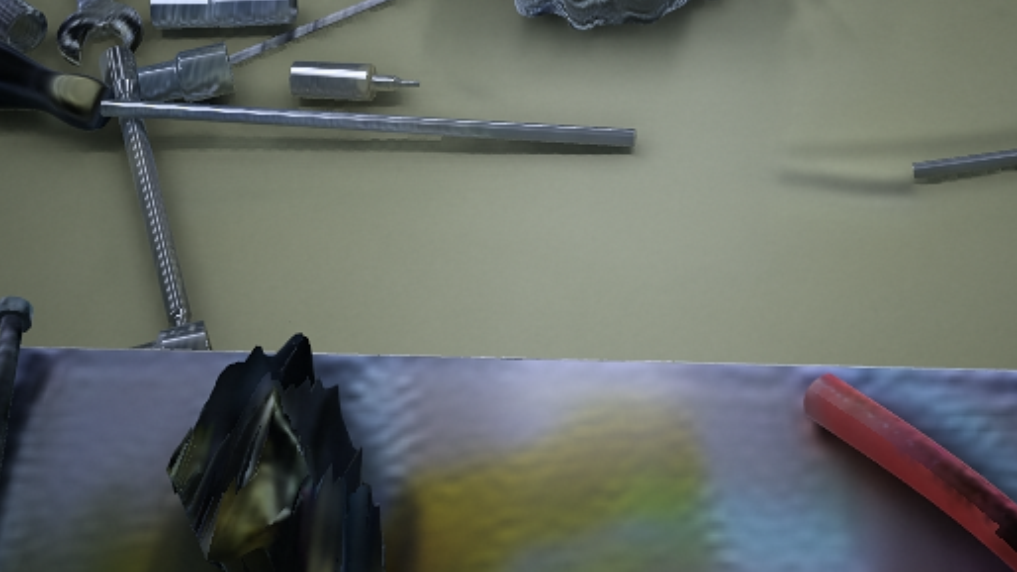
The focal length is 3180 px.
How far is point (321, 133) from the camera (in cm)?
106.1
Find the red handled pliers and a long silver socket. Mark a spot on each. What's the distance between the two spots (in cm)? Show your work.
Red handled pliers: pixel (950, 485), depth: about 81.9 cm
Long silver socket: pixel (270, 2), depth: about 109.8 cm
Gap in the image plane: about 24.7 cm
Depth gap = 109.8 - 81.9 = 27.9 cm
Total distance = sqrt(gap in the image plane^2 + depth gap^2) = sqrt(24.7^2 + 27.9^2) = 37.3 cm
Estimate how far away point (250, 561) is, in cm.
81.5
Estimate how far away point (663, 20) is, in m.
1.082
